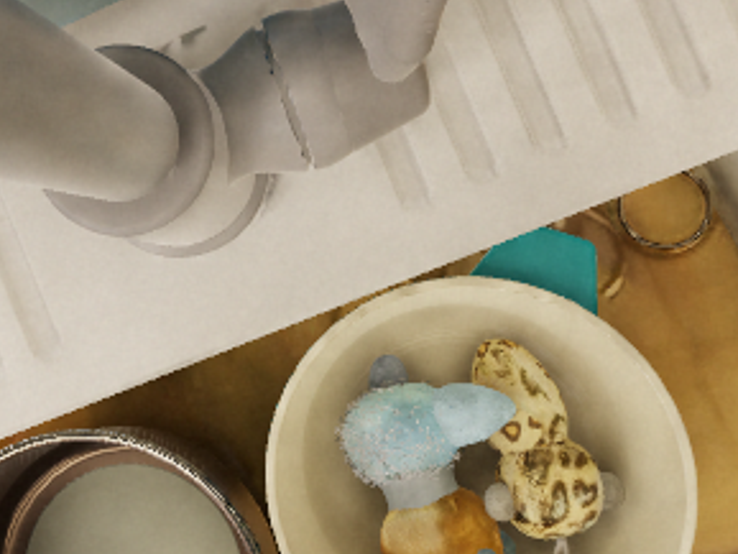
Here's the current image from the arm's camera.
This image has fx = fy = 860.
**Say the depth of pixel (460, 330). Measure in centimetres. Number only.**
32.5

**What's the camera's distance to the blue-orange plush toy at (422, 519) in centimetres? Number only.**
28.8

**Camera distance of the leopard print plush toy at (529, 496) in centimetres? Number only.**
29.2

